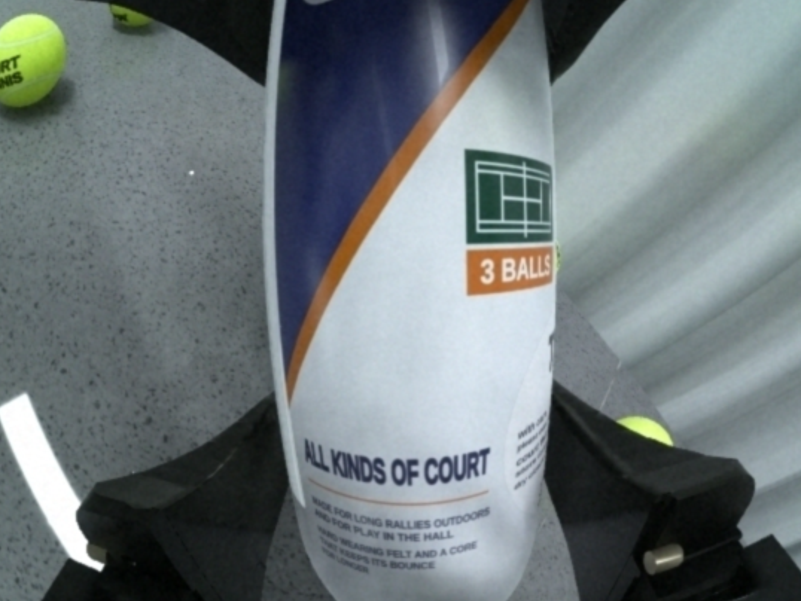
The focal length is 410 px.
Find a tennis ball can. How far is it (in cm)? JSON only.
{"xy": [457, 72], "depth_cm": 6.7}
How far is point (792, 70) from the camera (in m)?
0.222
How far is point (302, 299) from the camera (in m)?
0.074
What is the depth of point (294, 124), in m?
0.072
